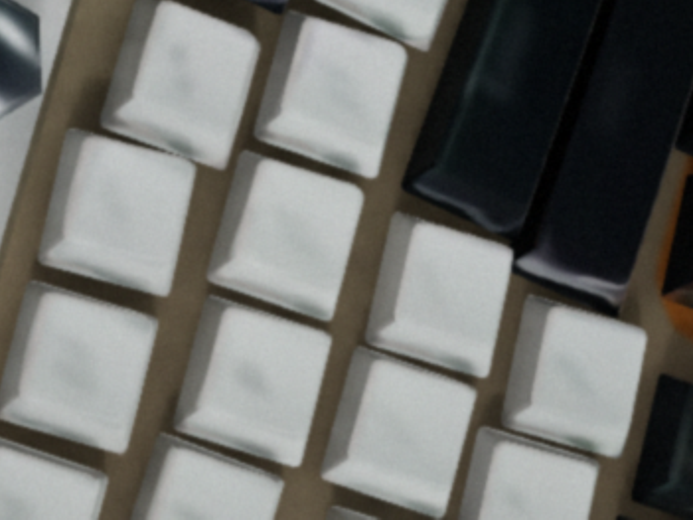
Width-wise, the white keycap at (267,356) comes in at 1.6 cm.
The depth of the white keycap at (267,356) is 37.8 cm.
